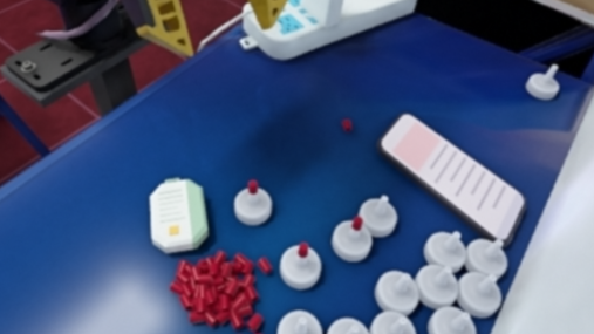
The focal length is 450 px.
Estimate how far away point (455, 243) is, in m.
0.359
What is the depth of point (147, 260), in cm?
36.7
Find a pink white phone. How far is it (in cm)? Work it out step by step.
Location: (410, 154)
Edges: (388, 129), (516, 226)
Size in the image = sqrt((516 - 388)^2 + (226 - 129)^2) = 161 px
True size ≈ 14.4 cm
Depth = focal length * true size / size in the image = 450 * 14.4 / 161 = 40.2 cm
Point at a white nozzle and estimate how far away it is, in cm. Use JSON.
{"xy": [480, 250], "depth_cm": 37.2}
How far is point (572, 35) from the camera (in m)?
0.549
